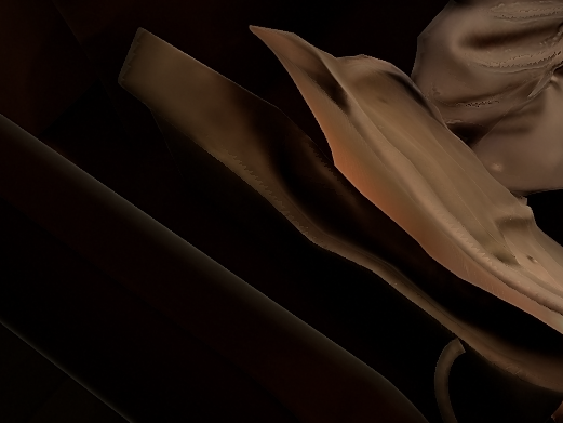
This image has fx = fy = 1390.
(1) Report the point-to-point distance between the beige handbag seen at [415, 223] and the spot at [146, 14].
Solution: 12.1 in.
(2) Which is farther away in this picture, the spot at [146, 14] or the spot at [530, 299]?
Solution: The spot at [146, 14].
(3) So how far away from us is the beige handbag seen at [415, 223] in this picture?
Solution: 43.5 in.
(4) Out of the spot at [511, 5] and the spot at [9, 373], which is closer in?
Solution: The spot at [511, 5].
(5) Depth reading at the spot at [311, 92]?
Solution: 42.1 in.
